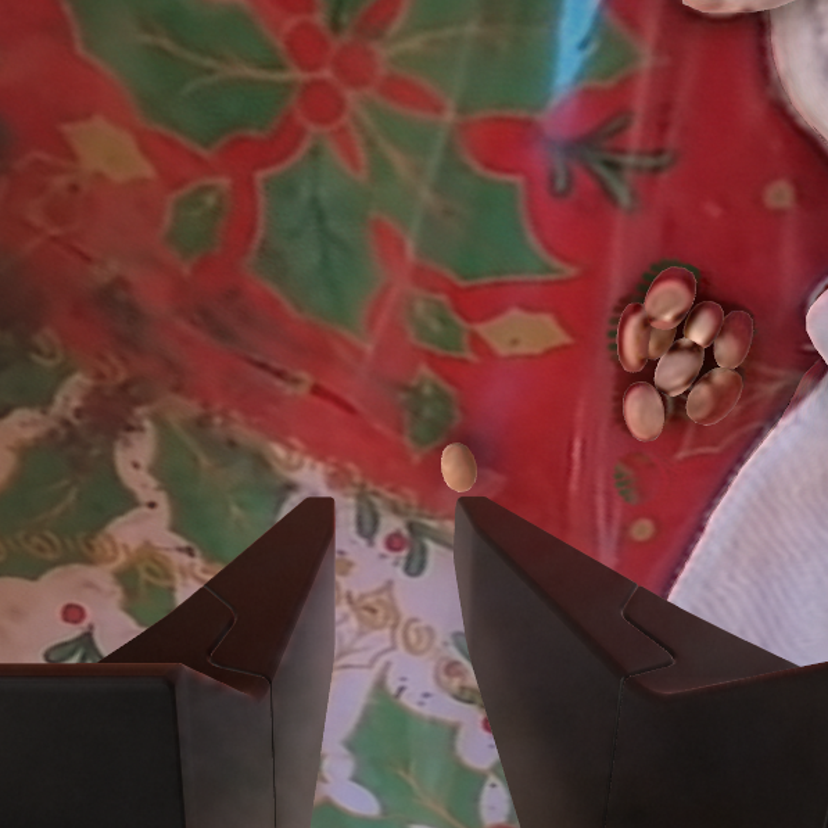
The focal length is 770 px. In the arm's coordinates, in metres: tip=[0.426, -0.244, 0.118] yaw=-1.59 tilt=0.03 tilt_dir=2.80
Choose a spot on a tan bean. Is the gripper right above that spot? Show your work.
Tan bean: at (459, 476)
Spot straight below the gripper: (382, 432)
Gap right in the image ≈ 0.014 m
Gap up in the image ≈ -0.006 m
Image right, in the arm's axes = (cos(yaw), sin(yaw)) = (cos(-1.59), sin(-1.59)) = (-0.019, -1.000)
Image up, in the arm's axes = (-sin(yaw), cos(yaw)) = (1.000, -0.019)
Move = gap right · image right + gap up · image up = 0.014 · (-0.019, -1.000) + (-0.006) · (1.000, -0.019) = (-0.006, -0.014) m
Target = tip + move = (0.426, -0.244) + (-0.006, -0.014) = (0.420, -0.258) m
Length of the move = √((-0.006)² + (-0.014)²) = 0.015 m
Lined up (within 0.02 m)? 0.015 < 0.02, so yes
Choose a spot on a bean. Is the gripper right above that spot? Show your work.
Bean: at (667, 293)
Spot straight below the gripper: (382, 432)
Gap right in the image ≈ 0.047 m
Gap up in the image ≈ 0.029 m
Image right, in the arm's axes = (cos(yaw), sin(yaw)) = (cos(-1.59), sin(-1.59)) = (-0.019, -1.000)
Image up, in the arm's axes = (-sin(yaw), cos(yaw)) = (1.000, -0.019)
Move = gap right · image right + gap up · image up = 0.047 · (-0.019, -1.000) + 0.029 · (1.000, -0.019) = (0.028, -0.048) m
Target = tip + move = (0.426, -0.244) + (0.028, -0.048) = (0.454, -0.292) m
Length of the move = √(0.028² + (-0.048)²) = 0.056 m
Lined up (within 0.02 m)? 0.056 ≥ 0.02, so no
